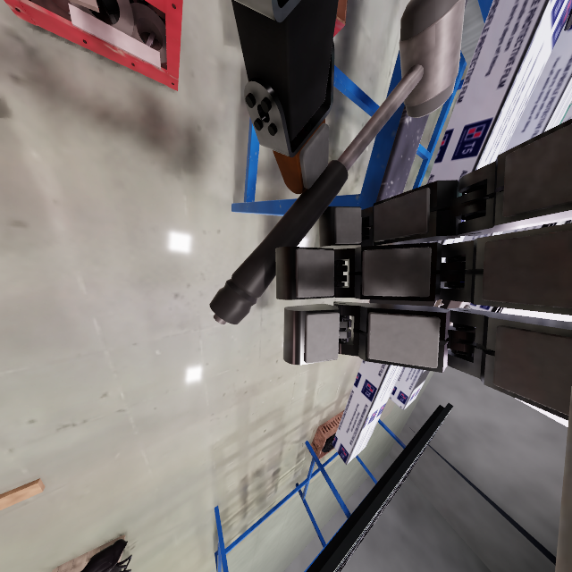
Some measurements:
**Where along the depth axis is the grey mallet seen at (436, 48), counting from the camera?**
10.6 cm.

**What distance is the wooden stick seen at (10, 495) from the camera at?**
81.2 cm.

**Say the depth of pixel (16, 332).**
65.3 cm.

**depth check: pixel (5, 192) vs pixel (510, 73), which is farther**
Pixel (5, 192).

**depth from camera for pixel (141, 85)**
60.1 cm.

**Measure the straight-line distance from the grey mallet seen at (436, 48) to pixel (16, 332).**
128.4 cm.

**Distance of pixel (214, 348) from the lens?**
112.7 cm.

